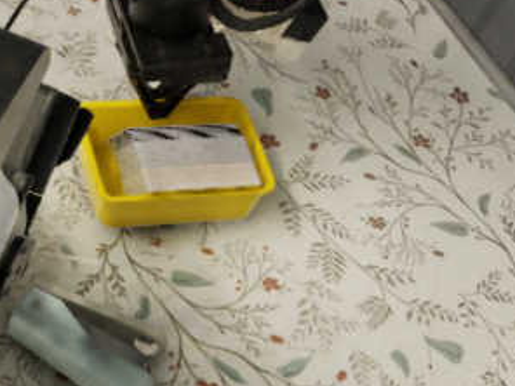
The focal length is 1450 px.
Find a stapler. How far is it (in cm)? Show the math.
Position in the image: (70, 348)
Edge pixels: (12, 313), (144, 368)
Size in the image = √((144 - 12)² + (368 - 313)²) = 143 px
True size ≈ 9.1 cm
Depth = focal length × true size / size in the image = 1450 × 9.1 / 143 = 92.3 cm
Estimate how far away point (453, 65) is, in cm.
127.0
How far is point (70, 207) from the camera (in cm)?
103.6
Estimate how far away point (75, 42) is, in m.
1.16
